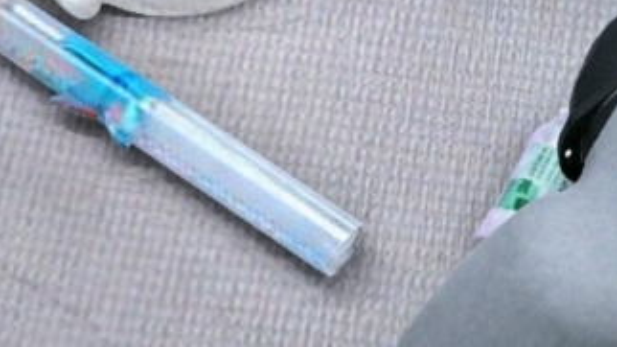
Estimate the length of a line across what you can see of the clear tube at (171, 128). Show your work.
Physical size ≈ 4.3 cm
Opposite edges: (153, 157), (187, 105)
Apparent size = √((187 - 153)² + (157 - 105)²) = 62 px
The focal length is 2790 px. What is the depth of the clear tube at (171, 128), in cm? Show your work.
Depth = focal length × physical size / apparent size = 2790 × 4.3 / 62 = 193.5 cm
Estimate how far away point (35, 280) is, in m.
1.904
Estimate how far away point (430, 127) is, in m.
1.964
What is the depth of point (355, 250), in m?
1.917
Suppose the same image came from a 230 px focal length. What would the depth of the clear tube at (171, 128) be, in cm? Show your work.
Depth = focal length × physical size / apparent size = 230 × 4.3 / 62 = 16.0 cm
